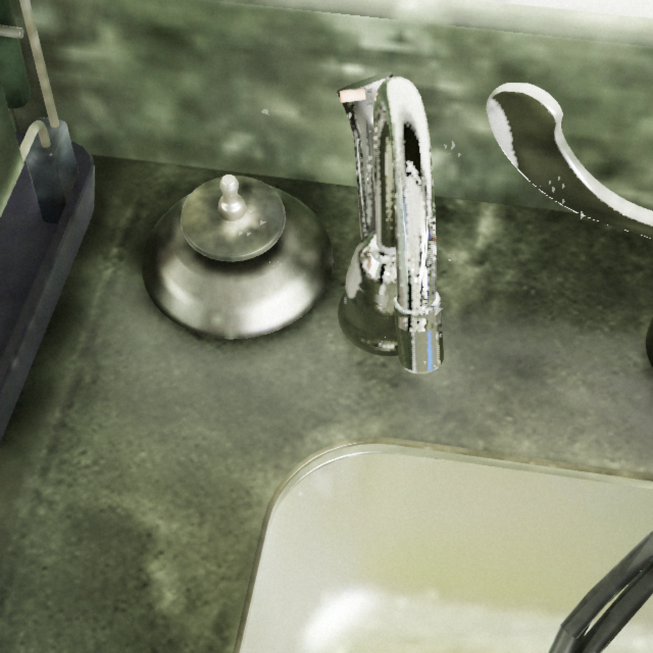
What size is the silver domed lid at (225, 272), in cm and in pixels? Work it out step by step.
Physical size ~ 7.4 cm
Edges: (175, 323), (298, 200)
Size in the image = sqrt((298 - 175)**2 + (323 - 200)**2) = 174 px
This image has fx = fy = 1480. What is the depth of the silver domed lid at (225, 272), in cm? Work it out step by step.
Depth = focal length * physical size / size in the image = 1480 * 7.4 / 174 = 62.9 cm
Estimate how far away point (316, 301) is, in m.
0.61
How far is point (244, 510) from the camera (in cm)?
55.7
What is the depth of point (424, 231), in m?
0.44
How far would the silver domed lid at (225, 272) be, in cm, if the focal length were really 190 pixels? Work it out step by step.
Depth = focal length * physical size / size in the image = 190 * 7.4 / 174 = 8.1 cm
